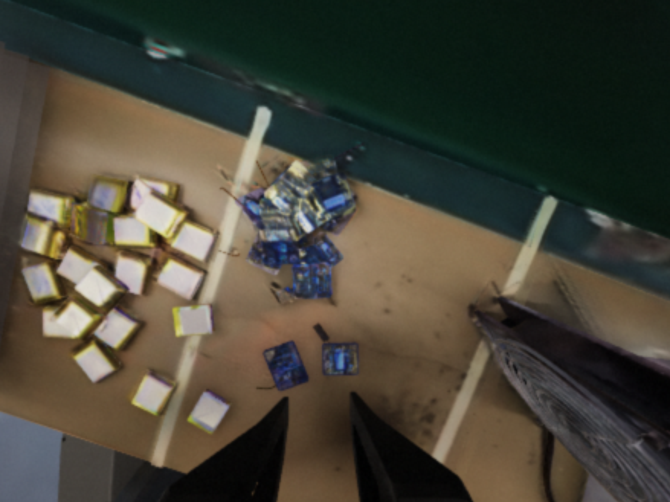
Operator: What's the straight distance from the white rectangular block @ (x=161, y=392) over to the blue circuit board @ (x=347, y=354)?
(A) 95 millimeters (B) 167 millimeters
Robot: B
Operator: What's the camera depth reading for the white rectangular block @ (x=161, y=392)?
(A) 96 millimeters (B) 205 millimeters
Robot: B
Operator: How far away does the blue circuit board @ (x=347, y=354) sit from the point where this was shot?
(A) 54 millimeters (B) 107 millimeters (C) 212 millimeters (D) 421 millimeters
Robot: C
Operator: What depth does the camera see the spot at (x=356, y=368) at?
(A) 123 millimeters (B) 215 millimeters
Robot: B
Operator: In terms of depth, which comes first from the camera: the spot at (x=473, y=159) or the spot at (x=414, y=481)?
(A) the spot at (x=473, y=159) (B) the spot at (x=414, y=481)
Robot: B
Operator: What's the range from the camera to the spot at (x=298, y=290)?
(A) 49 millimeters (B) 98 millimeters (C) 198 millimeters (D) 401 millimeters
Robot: C
